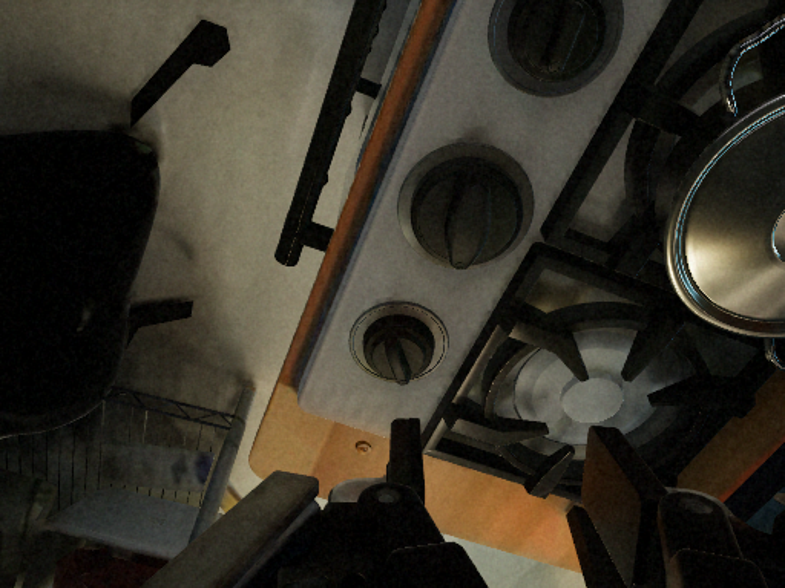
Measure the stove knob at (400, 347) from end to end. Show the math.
Physical span: about 3.6 cm
Endpoints: (366, 330), (430, 362)
Span in pixels = sqrt((430 - 366)^2 + (362 - 330)^2) = 72 px
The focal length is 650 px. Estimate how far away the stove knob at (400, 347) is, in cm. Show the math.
Distance from the camera = focal length * physical span / span in pixels = 650 * 3.6 / 72 = 32.5 cm
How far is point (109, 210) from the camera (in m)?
0.810
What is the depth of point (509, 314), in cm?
29.9
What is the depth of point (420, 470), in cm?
13.6
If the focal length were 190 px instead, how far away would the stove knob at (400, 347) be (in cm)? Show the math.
Distance from the camera = focal length * physical span / span in pixels = 190 * 3.6 / 72 = 9.5 cm
